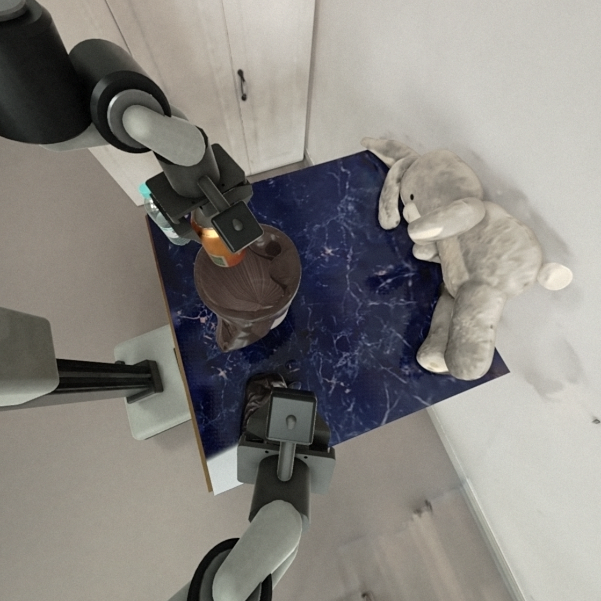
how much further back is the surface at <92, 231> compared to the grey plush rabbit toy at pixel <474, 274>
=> about 99.7 cm
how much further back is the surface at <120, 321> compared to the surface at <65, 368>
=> about 75.1 cm
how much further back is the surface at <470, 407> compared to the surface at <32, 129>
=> about 92.0 cm
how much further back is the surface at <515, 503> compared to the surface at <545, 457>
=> about 19.8 cm
